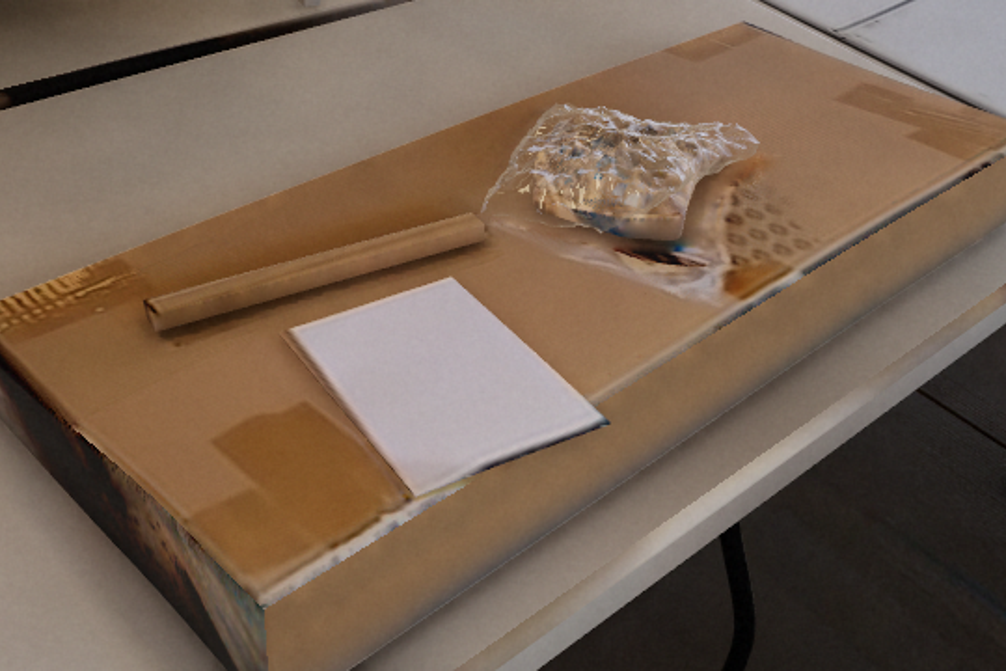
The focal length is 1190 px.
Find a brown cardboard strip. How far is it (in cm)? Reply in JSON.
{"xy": [367, 260], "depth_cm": 70.1}
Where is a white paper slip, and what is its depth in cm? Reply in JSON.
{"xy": [446, 373], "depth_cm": 62.7}
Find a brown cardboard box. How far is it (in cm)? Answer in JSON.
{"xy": [809, 213], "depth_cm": 78.6}
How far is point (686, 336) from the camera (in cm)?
66.7
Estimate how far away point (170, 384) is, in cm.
61.9
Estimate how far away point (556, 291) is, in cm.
70.0
